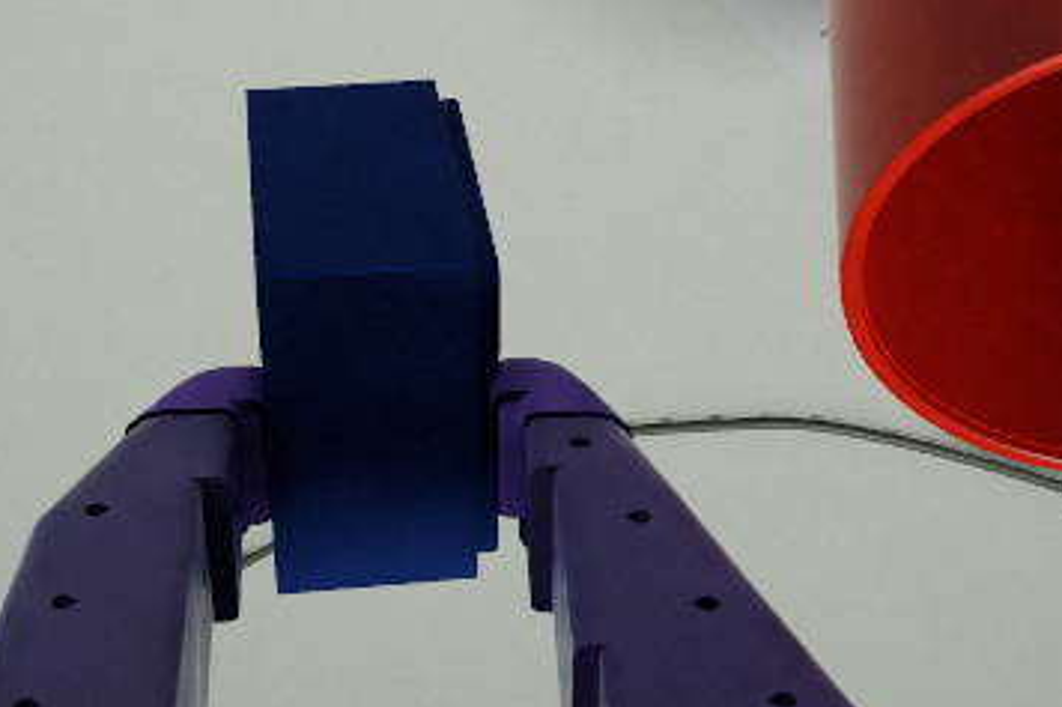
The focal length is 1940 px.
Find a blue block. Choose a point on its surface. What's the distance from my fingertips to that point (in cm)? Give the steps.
Where the fingertips would meet: pixel (330, 392), depth ≈ 16.1 cm
Blue block: pixel (413, 428), depth ≈ 15.4 cm
Forward = object depth − fingertip depth = 15.4 − 16.1 = -0.7 cm
Right of the fingertips ≈ 0.7 cm
Down from the fingertips ≈ 0.2 cm
Total distance = √(forward² + right² + down²) = √((-0.7)² + 0.7² + 0.2²) = 1.0 cm
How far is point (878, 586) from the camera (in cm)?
40.3
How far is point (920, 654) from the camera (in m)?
0.42
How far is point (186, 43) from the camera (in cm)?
31.4
